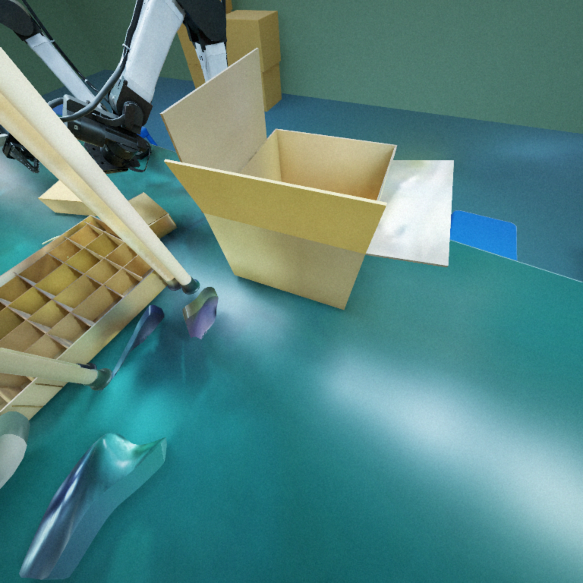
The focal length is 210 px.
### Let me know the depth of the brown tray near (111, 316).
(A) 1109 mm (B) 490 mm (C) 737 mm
(B)

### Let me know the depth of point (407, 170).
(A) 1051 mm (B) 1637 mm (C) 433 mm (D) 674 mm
(C)

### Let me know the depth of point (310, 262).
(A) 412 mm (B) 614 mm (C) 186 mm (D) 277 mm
(A)

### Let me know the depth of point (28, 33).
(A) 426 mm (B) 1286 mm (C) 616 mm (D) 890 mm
(C)

